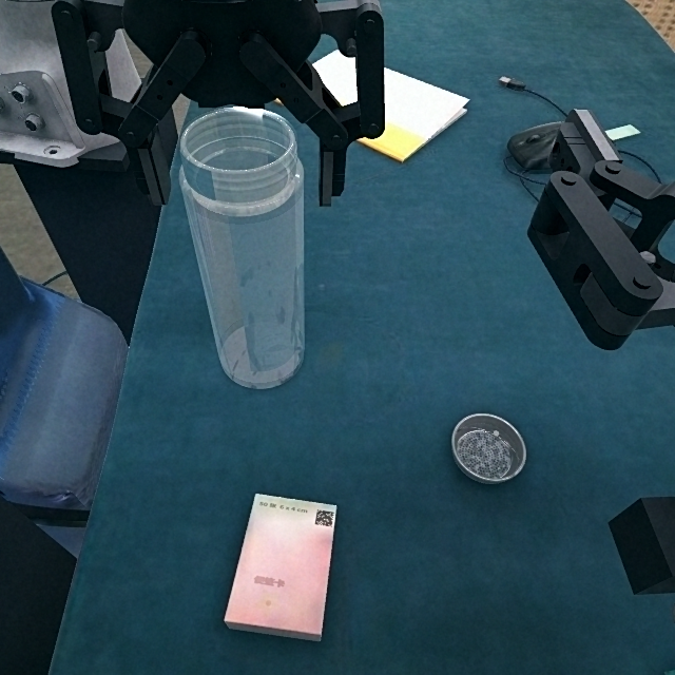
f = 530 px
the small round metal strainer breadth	0.052 metres.
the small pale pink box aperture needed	0.053 metres.
